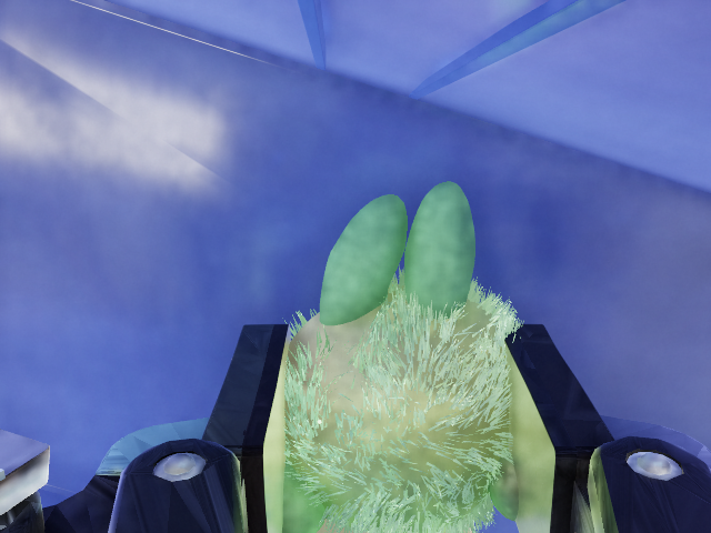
Check whether the distance from the camera to the green toy seen at x=431, y=431 exceeds 5 cm. Reply YES or NO. YES
How much distance separates the camera from the point at x=223, y=422 in centimetres? Reply in plain English. 8.4 cm, roughly.
What depth would a depth sensor at the camera report for the point at x=39, y=102 in centimetres? Reply in plain English. Looks like 12.2 cm.
What's the as-the-crow-flies distance from the point at x=223, y=422 to the green toy seen at x=431, y=431 in centimetres? Reply in plain English. About 2.9 cm.
From the viewpoint of this shot, is the point at x=567, y=415 under 4 cm away? Reply YES or NO. NO
Camera distance of the point at x=53, y=20 in centimetres? Reply in plain English. 11.8 cm or so.
How far is the point at x=614, y=303 located from the point at x=303, y=335 in centimetres? Reply in plain English. Roughly 5.9 cm.
